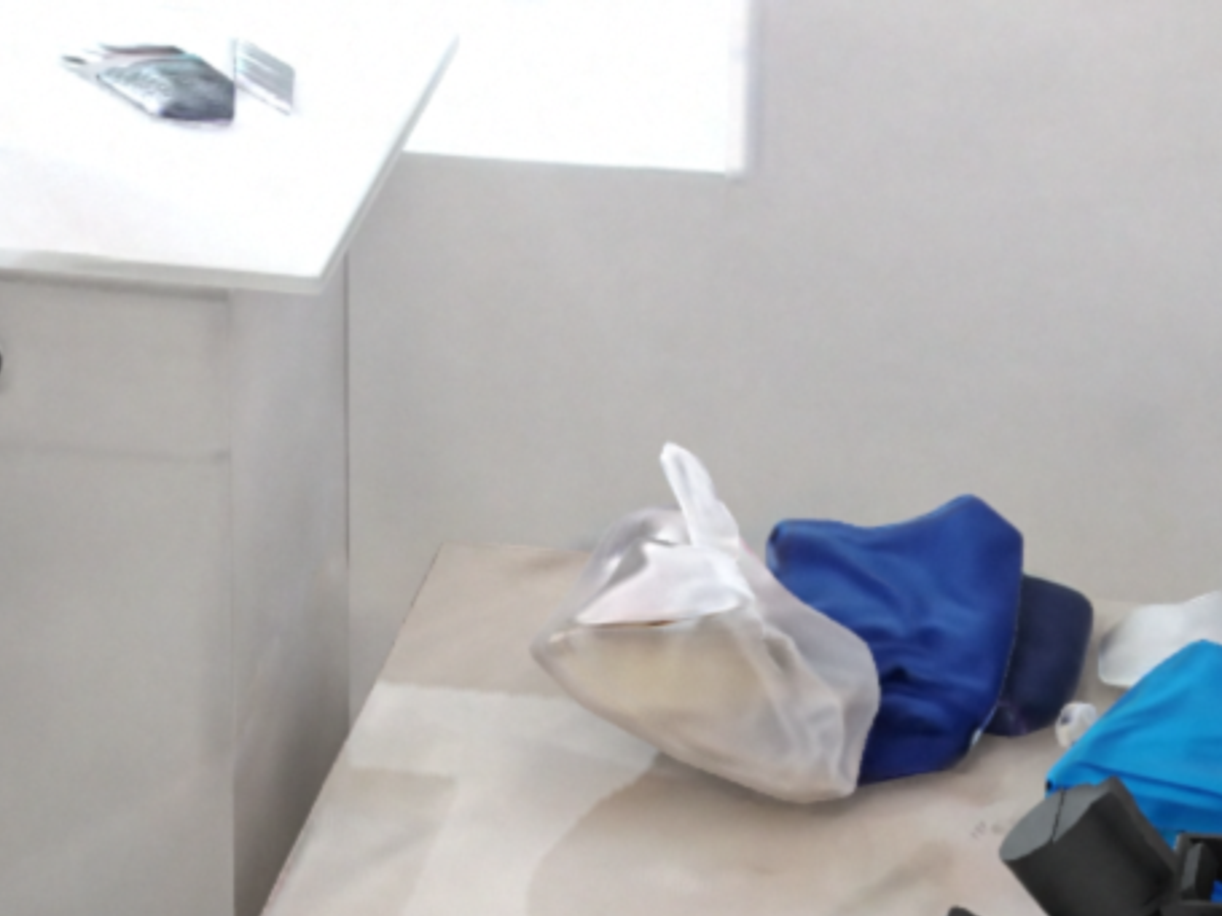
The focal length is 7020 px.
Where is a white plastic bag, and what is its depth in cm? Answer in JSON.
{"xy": [664, 624], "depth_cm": 433.7}
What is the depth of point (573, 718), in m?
4.477
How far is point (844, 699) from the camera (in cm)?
436.9
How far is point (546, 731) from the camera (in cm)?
445.8
